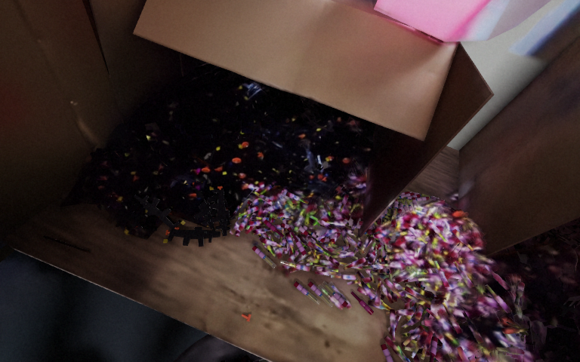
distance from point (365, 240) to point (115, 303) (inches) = 42.1
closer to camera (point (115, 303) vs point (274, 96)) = point (274, 96)
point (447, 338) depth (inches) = 19.1
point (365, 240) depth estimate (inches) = 24.2
